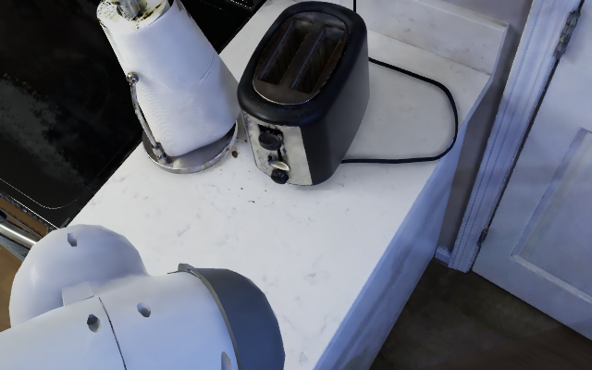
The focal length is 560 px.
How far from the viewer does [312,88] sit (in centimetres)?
90.2

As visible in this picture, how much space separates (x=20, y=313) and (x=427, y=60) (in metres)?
0.846

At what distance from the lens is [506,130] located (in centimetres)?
111.6

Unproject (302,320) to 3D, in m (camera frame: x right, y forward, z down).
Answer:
(0.010, 0.826, 0.201)

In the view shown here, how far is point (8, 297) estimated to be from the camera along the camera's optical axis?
191.4cm

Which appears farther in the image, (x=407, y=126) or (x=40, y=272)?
(x=407, y=126)

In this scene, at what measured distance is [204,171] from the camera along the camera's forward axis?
38.44 inches

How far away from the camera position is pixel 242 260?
885 mm

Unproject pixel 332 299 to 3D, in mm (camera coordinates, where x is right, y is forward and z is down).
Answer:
(55, 836, 171)

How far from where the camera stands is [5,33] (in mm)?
1218

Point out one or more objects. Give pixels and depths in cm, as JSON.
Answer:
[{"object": "paper towel holder", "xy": [159, 157], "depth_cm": 95.9}, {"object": "toaster power cord", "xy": [394, 67], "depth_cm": 103.4}, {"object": "black toaster", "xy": [297, 109], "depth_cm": 77.8}]

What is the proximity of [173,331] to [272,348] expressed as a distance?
64mm

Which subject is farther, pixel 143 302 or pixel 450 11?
pixel 450 11

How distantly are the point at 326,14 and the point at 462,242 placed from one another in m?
0.963

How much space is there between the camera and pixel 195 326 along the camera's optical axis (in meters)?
0.334

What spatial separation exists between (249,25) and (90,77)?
0.338 meters

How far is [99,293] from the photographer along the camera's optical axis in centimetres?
37.5
